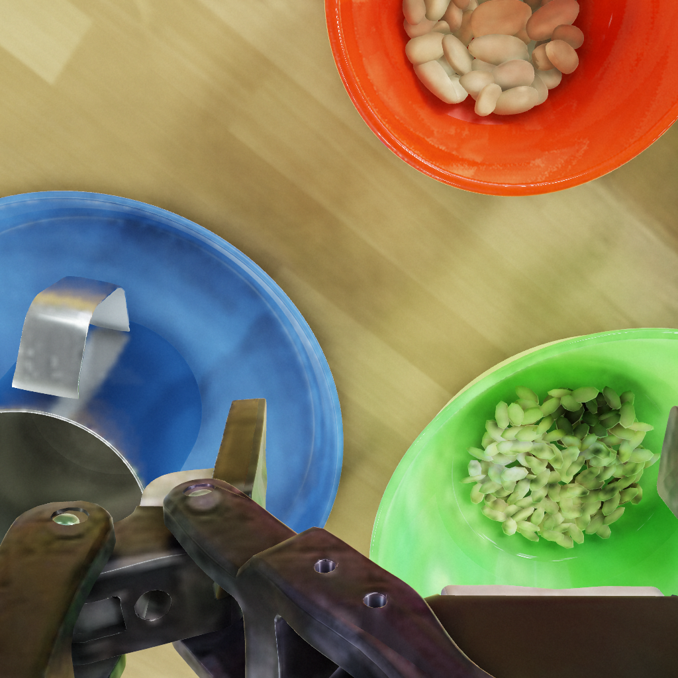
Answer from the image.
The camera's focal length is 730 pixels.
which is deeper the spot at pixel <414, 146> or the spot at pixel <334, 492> the spot at pixel <334, 492>
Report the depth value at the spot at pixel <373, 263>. 27.3cm
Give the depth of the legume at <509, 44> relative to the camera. 23.8cm
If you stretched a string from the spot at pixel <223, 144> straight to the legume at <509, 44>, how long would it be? 10.2cm
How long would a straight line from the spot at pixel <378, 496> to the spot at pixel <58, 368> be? 15.4cm
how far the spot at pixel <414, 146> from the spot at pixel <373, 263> 6.7cm
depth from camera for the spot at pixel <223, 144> 25.8cm
